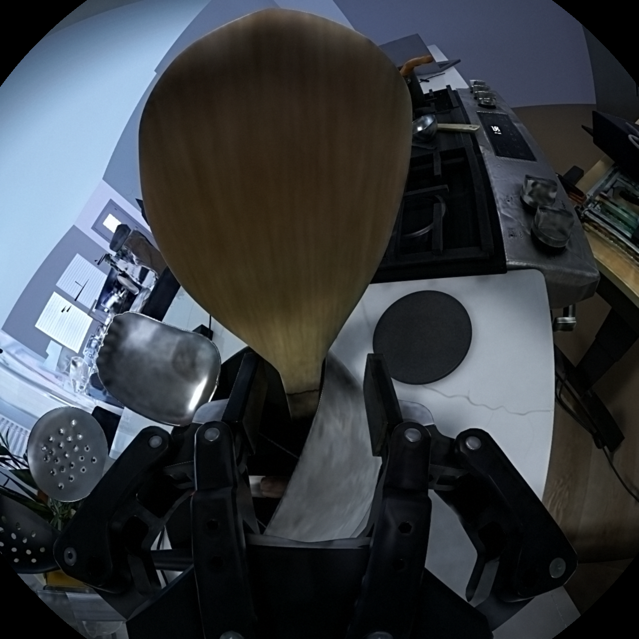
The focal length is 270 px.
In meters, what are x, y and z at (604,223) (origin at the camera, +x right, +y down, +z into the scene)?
(0.576, -0.193, 0.307)

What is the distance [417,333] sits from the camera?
0.28 metres

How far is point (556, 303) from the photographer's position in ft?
0.87

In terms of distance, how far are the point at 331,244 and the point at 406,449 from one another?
0.06 meters

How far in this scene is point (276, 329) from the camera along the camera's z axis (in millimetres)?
86

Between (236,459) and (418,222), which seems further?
(418,222)

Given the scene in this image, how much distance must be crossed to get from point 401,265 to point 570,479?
3.537 ft

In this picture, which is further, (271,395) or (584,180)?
(584,180)

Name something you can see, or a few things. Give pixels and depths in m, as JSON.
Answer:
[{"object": "range knob", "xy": [554, 229], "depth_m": 0.218}, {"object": "steel slotted spoon", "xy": [91, 436], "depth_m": 0.152}, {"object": "stovetop grate", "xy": [482, 212], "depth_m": 0.272}, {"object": "wooden spoon", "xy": [303, 113], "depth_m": 0.039}, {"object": "flat black disc", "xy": [433, 346], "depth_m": 0.259}, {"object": "steel ladle", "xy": [429, 128], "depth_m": 0.391}]

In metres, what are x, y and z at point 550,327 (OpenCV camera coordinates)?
(0.224, 0.008, 0.198)

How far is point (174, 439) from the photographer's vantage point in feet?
0.24

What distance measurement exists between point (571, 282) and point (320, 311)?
1.093 feet

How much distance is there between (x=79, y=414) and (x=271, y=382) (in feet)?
0.58

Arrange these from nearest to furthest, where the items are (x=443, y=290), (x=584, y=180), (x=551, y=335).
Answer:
1. (x=551, y=335)
2. (x=443, y=290)
3. (x=584, y=180)

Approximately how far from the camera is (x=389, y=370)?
27.4 centimetres

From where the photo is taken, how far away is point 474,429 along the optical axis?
70mm

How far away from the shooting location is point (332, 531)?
138mm

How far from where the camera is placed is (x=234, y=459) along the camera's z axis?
0.217 feet
